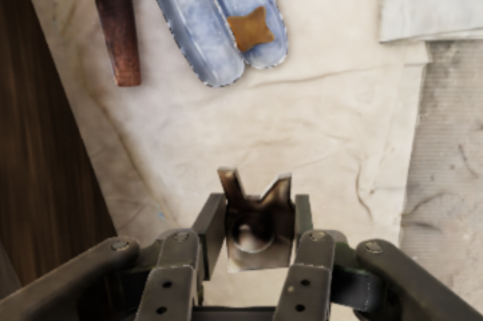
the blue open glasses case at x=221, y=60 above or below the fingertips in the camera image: above
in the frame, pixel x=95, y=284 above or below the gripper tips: below
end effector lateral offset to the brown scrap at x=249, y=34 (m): left 0.035
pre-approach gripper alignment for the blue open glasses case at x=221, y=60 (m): left 0.071 and up 0.058
